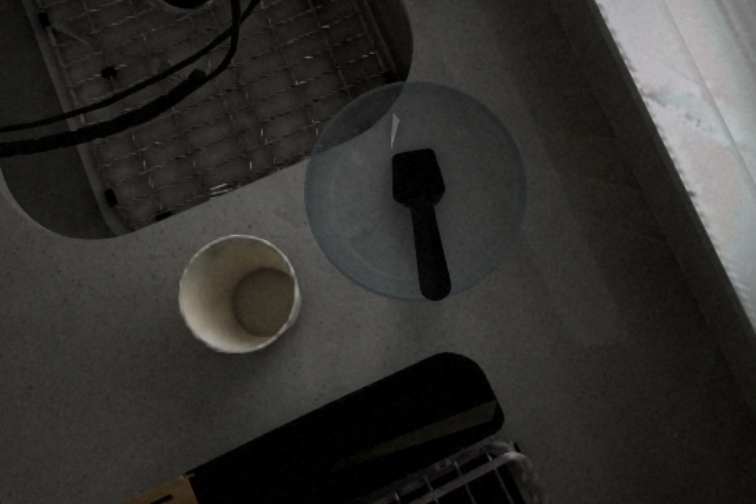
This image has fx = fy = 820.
### Between the black utensil at [426, 177] and the paper cup at [254, 283], what's the distance?
A: 9 centimeters B: 3 centimeters C: 5 centimeters D: 18 centimeters
D

### Estimate the distance from the camera to the black utensil at [426, 177].
A: 73 centimeters B: 116 centimeters
A

### Before I do anything, I need to know how wide the paper cup at [254, 283] is.
A: 5 centimeters B: 9 centimeters
B

